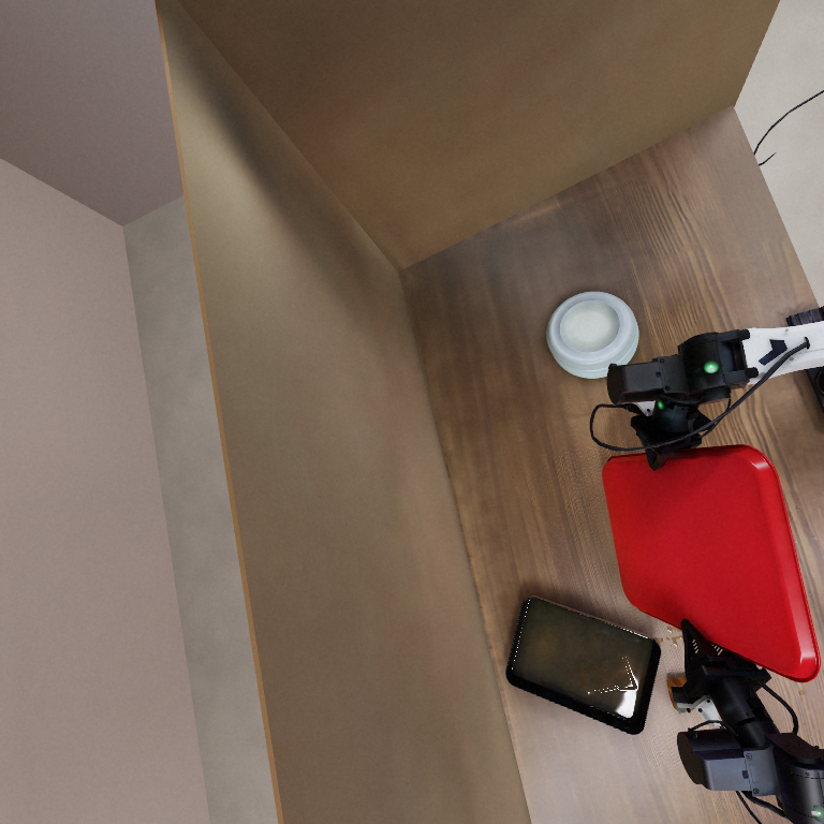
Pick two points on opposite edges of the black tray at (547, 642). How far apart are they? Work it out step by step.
Actual size ≈ 19.1 cm
Edge pixels: (568, 709), (599, 618)
Size in the image = √((599 − 568)² + (709 − 618)²) = 96 px
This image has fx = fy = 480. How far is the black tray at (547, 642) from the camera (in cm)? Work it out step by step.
Distance = focal length × actual size ÷ size in the image = 480 × 19.1 ÷ 96 = 95.5 cm
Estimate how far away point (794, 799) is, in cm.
53.6
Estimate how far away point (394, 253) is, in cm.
114.0
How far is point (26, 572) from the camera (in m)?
1.630
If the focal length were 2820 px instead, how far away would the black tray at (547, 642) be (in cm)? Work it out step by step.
Distance = focal length × actual size ÷ size in the image = 2820 × 19.1 ÷ 96 = 561.1 cm
